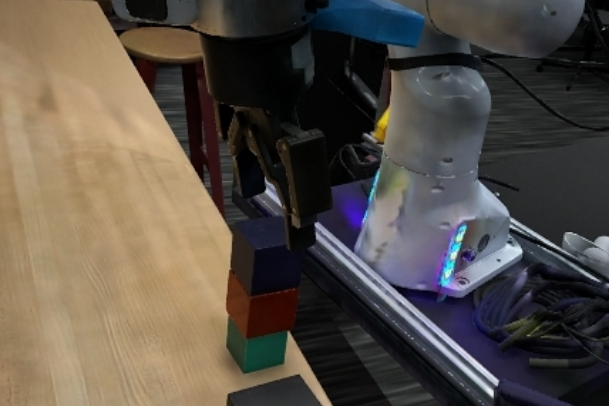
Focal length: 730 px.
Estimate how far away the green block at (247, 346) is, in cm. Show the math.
True span: about 6.1 cm
Endpoints: (226, 344), (285, 351)
Span in the image = sqrt((285 - 226)^2 + (351 - 344)^2) = 59 px
Distance = focal length * true span / span in the image = 730 * 6.1 / 59 = 75.5 cm
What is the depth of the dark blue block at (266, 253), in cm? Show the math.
True span: about 6.9 cm
Endpoints: (261, 218), (272, 291)
Span in the image = sqrt((272 - 261)^2 + (291 - 218)^2) = 74 px
Distance = focal length * true span / span in the image = 730 * 6.9 / 74 = 68.1 cm
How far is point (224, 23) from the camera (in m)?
0.45
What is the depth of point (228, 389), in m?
0.69
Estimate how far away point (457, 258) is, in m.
0.85
